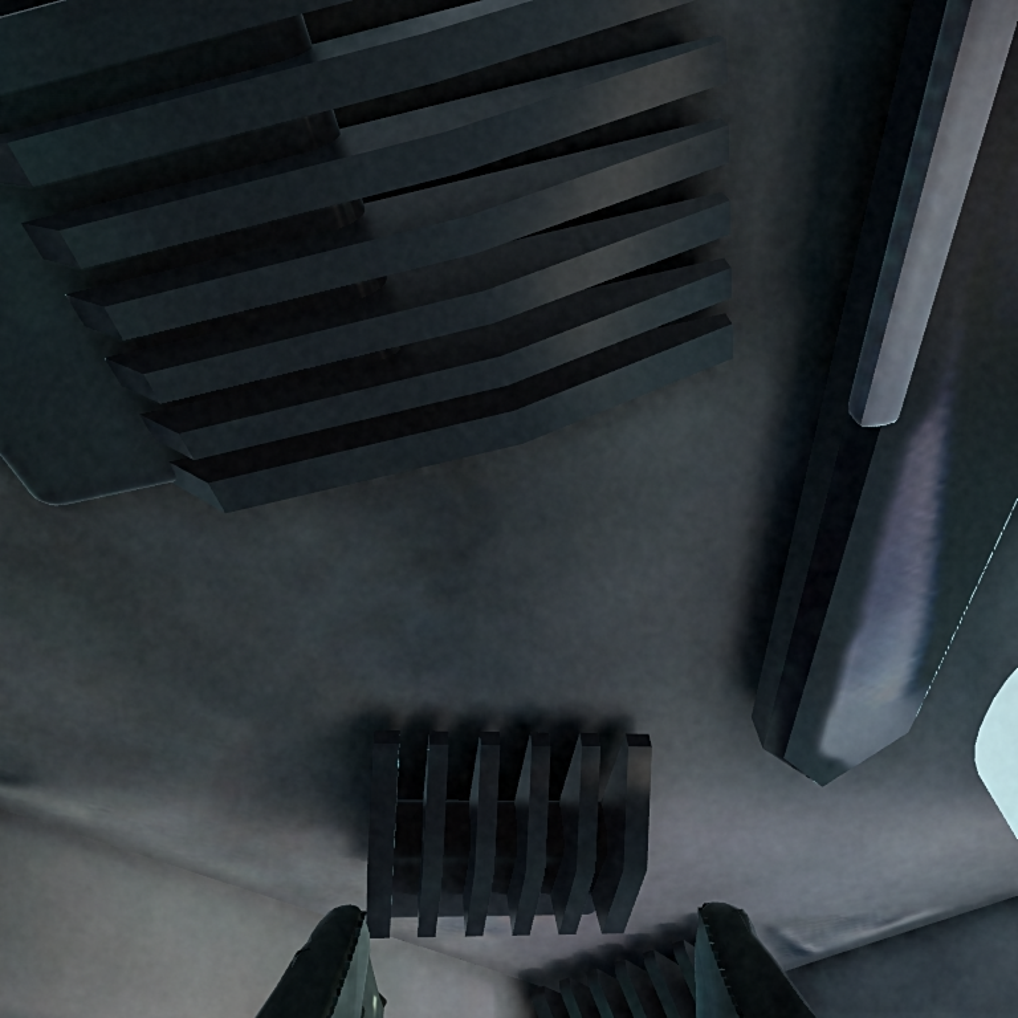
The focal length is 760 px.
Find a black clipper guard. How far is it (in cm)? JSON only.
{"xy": [507, 845], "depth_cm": 10.5}
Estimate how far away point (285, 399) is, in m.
0.06
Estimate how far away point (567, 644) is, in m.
0.09
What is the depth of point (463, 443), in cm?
6.0
